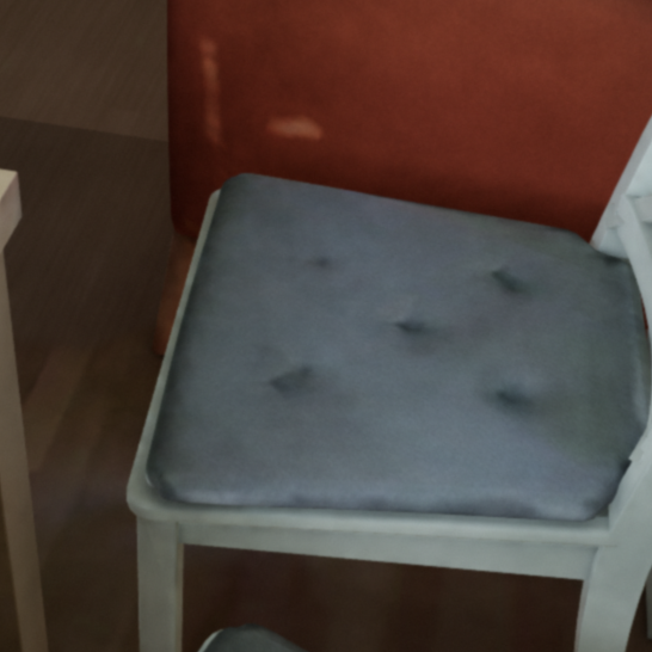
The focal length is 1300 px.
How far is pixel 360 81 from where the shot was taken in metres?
1.411

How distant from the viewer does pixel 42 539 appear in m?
1.537

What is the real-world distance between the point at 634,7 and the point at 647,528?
55.4cm

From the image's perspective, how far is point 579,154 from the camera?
1411 millimetres

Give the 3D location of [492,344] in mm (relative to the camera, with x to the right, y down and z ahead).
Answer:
(144, 16, 1122)

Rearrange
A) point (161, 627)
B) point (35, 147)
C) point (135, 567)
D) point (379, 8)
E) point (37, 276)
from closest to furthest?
point (161, 627), point (379, 8), point (135, 567), point (37, 276), point (35, 147)

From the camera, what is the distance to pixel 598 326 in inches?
45.63

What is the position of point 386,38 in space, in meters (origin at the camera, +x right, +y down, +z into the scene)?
(0.064, -0.303, 1.370)

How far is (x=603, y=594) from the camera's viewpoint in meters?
1.073

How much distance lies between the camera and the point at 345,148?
4.831ft

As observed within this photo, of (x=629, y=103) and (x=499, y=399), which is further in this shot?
(x=629, y=103)

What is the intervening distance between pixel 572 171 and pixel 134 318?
70.5 cm

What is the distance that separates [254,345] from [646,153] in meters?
0.400

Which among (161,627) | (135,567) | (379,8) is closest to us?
(161,627)

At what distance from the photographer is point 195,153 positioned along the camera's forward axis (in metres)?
1.528

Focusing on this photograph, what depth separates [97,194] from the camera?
2.064 m

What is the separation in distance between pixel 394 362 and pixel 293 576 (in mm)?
515

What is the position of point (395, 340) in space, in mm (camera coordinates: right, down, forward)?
(60, 13, 1116)

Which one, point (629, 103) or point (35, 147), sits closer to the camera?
point (629, 103)

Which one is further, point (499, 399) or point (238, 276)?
point (238, 276)

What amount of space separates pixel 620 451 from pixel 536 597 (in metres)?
0.530

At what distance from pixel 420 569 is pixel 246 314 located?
54.8 cm

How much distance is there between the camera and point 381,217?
4.111 feet
